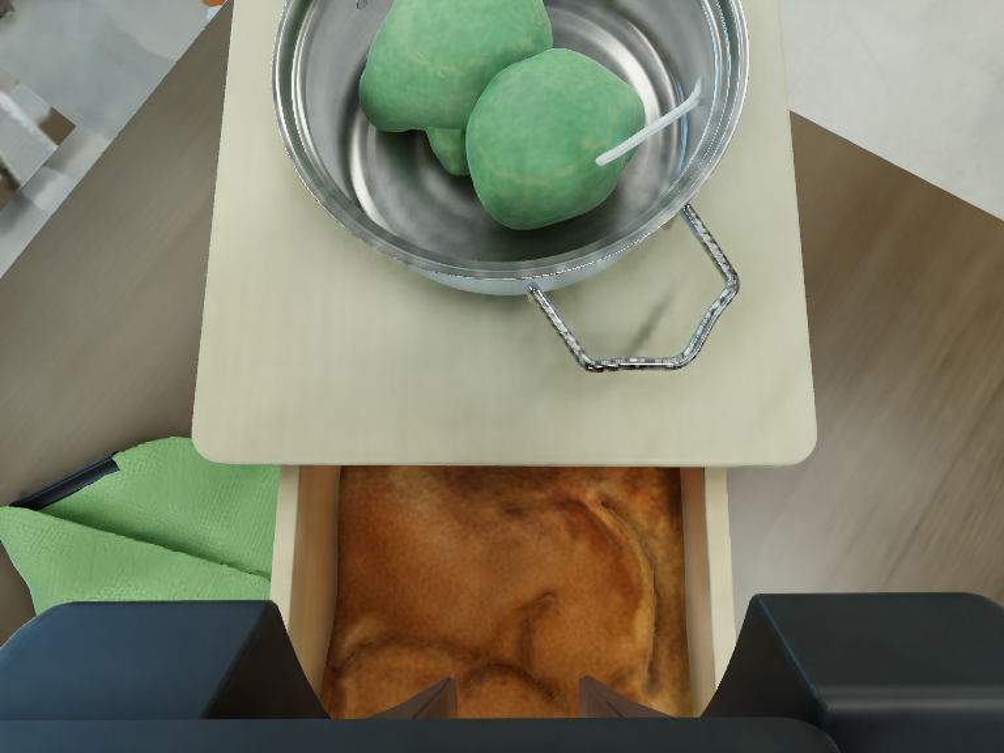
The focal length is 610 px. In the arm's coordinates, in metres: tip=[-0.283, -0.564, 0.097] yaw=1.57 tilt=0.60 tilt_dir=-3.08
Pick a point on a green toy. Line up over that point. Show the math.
Green toy: at (459, 88)
Where the gripper would land: (520, 667)
Offset right in the image ≈ -0.009 m
Offset up in the image ≈ 0.132 m
Image right, in the arm's axes = (cos(yaw), sin(yaw)) = (cos(1.57), sin(1.57)) = (0.001, 1.000)
Image up, in the arm's axes = (-sin(yaw), cos(yaw)) = (-1.000, 0.001)
Move = offset right · image right + offset up · image up = -0.009 · (0.001, 1.000) + 0.132 · (-1.000, 0.001) = (-0.132, -0.009) m
Goal = tip + move = (-0.283, -0.564) + (-0.132, -0.009) = (-0.415, -0.573) m
Distance to move = √((-0.132)² + (-0.009)²) = 0.132 m
Lined up already (within 0.02 m)? 0.132 ≥ 0.02, so no
